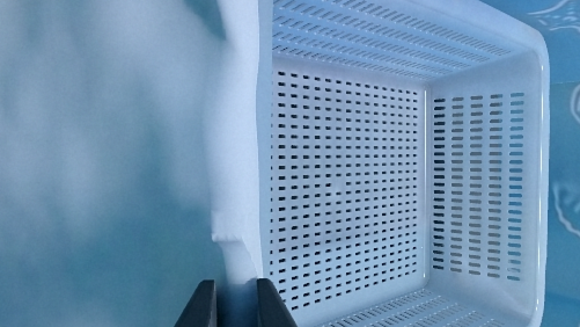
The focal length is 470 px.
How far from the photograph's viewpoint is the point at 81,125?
144 mm

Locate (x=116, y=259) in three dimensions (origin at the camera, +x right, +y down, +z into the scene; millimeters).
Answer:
(-53, 29, 138)

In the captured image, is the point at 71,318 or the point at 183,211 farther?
the point at 71,318

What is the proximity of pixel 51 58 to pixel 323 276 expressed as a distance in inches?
10.73

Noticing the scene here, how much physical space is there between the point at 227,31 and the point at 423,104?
372mm

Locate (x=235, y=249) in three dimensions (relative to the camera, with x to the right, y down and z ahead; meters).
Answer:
(-0.013, 0.020, 0.106)

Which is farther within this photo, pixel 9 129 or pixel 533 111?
pixel 533 111

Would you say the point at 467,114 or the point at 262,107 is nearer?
the point at 262,107

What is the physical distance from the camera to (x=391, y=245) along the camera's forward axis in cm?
44.9

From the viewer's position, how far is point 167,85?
0.13 m

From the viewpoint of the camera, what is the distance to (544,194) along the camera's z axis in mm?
423

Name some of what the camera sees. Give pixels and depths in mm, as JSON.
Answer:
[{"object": "white plastic basket", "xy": [450, 65], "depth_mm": 414}]

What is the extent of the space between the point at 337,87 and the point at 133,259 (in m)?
0.27

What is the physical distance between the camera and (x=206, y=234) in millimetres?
112

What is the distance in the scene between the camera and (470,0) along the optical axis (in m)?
0.31

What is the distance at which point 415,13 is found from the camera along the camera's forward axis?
28.7 centimetres

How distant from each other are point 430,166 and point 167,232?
0.38m

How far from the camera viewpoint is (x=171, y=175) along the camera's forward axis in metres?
0.12
